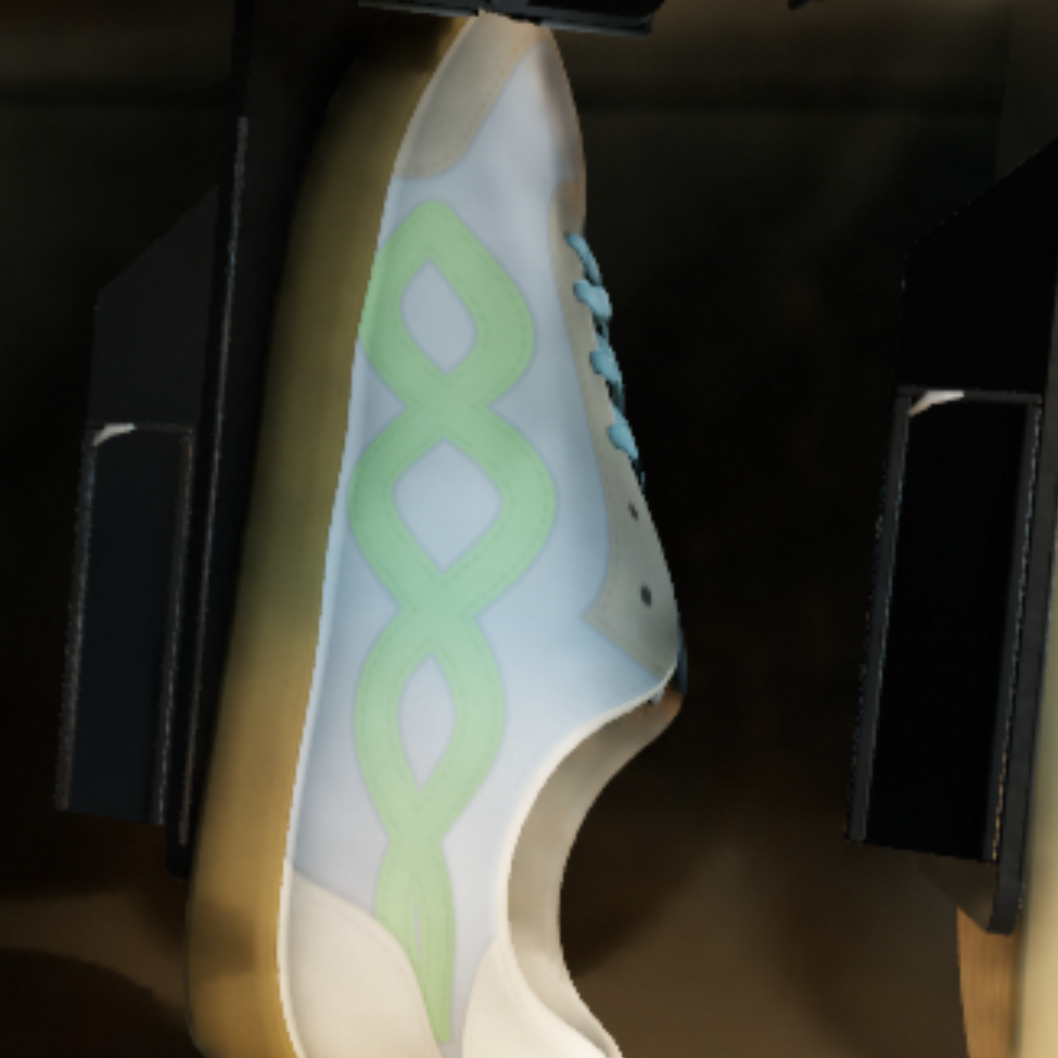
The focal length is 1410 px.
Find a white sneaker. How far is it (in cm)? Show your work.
Pixel: (460, 613)
Edge pixels: (244, 525), (673, 587)
Size in the image = √((673 − 244)² + (587 − 525)²) = 433 px
Real size ≈ 8.5 cm
Distance = focal length × real size ÷ size in the image = 1410 × 8.5 ÷ 433 = 27.7 cm
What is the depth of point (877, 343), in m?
0.360
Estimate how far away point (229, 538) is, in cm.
27.5
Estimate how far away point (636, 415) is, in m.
0.377
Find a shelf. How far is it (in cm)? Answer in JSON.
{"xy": [958, 659], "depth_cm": 22.9}
